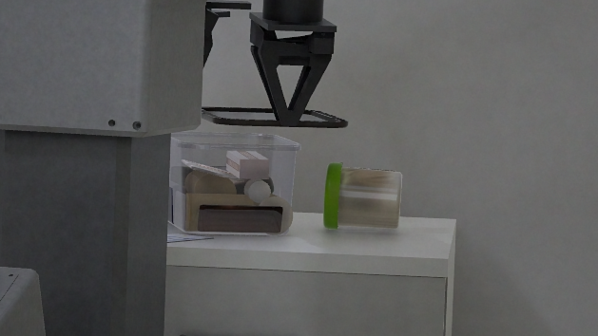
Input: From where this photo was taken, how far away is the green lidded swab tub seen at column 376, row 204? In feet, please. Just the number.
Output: 11
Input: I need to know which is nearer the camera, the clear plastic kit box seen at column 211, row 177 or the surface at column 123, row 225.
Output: surface at column 123, row 225
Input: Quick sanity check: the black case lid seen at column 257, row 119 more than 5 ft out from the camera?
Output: yes
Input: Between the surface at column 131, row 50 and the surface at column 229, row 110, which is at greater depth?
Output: surface at column 229, row 110
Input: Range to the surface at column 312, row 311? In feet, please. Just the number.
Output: 10
